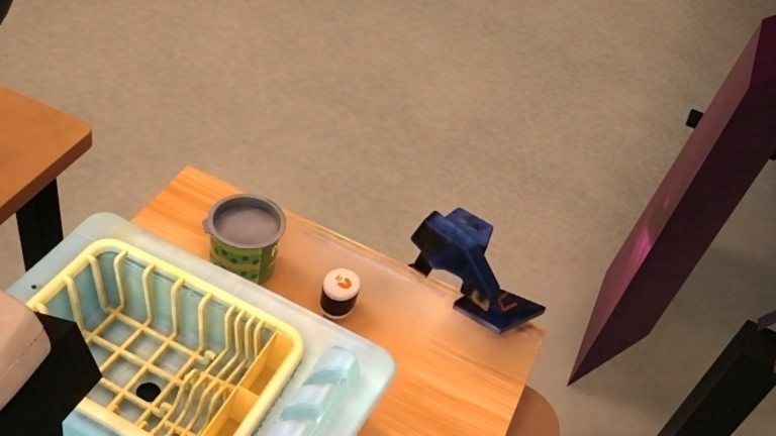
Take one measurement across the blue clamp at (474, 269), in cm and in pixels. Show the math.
True size ≈ 13.8 cm
Opposite edges: (422, 221), (529, 319)
Apparent size = √((529 - 422)² + (319 - 221)²) = 145 px
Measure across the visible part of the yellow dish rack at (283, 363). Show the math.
True size ≈ 18.5 cm
Opposite edges: (37, 292), (265, 411)
Apparent size = √((265 - 37)² + (411 - 292)²) = 257 px
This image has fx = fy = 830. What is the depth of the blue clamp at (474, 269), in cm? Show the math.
Depth = focal length · true size / apparent size = 830 · 13.8 / 145 = 79.0 cm
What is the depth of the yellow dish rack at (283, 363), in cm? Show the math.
Depth = focal length · true size / apparent size = 830 · 18.5 / 257 = 59.7 cm
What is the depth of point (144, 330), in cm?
64.4
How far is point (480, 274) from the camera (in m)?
0.726
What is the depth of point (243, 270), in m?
0.720
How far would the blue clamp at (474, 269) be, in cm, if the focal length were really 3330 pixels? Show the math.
Depth = focal length · true size / apparent size = 3330 · 13.8 / 145 = 316.9 cm
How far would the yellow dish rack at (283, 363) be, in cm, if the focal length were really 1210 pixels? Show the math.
Depth = focal length · true size / apparent size = 1210 · 18.5 / 257 = 87.1 cm
